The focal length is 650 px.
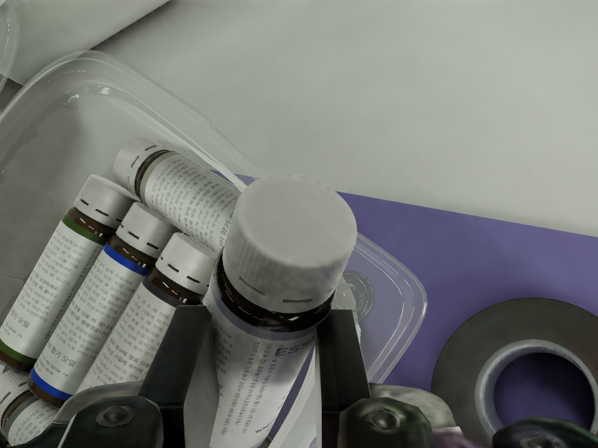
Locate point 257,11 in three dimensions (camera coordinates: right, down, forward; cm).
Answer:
(-1.7, -8.7, 26.3)

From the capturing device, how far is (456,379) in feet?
0.556

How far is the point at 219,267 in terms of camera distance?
117 millimetres

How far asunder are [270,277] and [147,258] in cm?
13.4

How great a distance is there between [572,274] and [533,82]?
6.4 centimetres

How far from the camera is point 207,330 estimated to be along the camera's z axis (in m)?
0.116

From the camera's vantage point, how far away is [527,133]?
205 mm

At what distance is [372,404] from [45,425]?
176 mm

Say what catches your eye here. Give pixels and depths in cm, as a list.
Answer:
- small white bottle (256, 279): 10.7 cm

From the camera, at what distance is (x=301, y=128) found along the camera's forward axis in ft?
0.790

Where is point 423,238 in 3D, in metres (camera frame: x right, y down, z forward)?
(0.040, 0.005, 0.209)

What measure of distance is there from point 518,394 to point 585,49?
0.357 ft

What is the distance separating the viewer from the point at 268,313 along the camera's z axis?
0.112 meters

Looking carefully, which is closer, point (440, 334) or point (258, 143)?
point (440, 334)

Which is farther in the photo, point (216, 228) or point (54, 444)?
point (216, 228)

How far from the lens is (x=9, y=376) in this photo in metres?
0.241

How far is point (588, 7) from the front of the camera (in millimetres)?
206

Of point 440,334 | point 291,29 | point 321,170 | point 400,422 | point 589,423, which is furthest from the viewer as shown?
point 291,29
